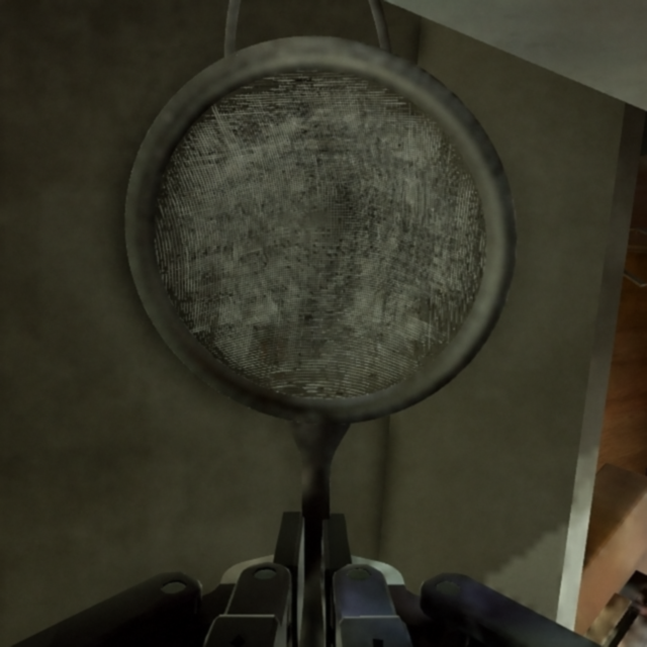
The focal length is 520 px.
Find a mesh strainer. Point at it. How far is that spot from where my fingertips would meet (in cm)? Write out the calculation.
Where the fingertips would meet: pixel (315, 544), depth ≈ 16.1 cm
Mesh strainer: pixel (390, 71), depth ≈ 11.2 cm
Forward = object depth − fingertip depth = 11.2 − 16.1 = -4.9 cm
Right of the fingertips ≈ 1.7 cm
Down from the fingertips ≈ -12.3 cm
Total distance = √(forward² + right² + down²) = √((-4.9)² + 1.7² + (-12.3)²) = 13.3 cm
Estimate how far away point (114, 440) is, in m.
0.16
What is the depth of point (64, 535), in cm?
15.3
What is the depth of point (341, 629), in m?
0.09
